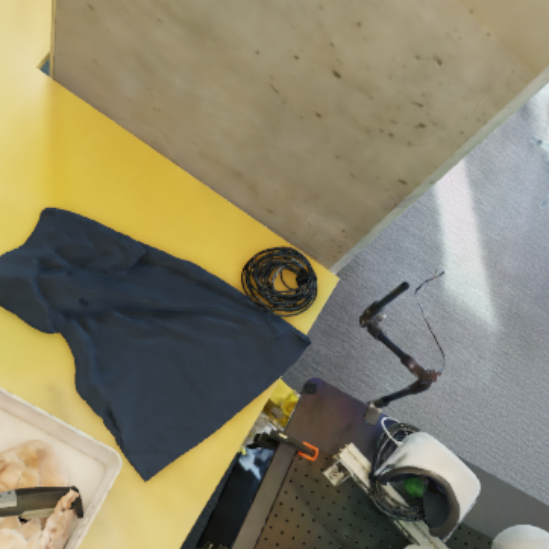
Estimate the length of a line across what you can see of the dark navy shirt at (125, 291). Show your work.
Real span ≈ 55.0 cm
Endpoints: (54, 207), (232, 416)
Span in pixels = sqrt((232 - 54)^2 + (416 - 207)^2) = 275 px
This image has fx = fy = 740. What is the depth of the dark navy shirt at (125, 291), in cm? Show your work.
Depth = focal length * real span / span in pixels = 740 * 55.0 / 275 = 148.0 cm
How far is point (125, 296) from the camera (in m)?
1.472
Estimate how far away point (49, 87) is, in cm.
155.9
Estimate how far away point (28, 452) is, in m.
1.337
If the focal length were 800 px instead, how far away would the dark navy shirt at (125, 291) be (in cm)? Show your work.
Depth = focal length * real span / span in pixels = 800 * 55.0 / 275 = 160.0 cm
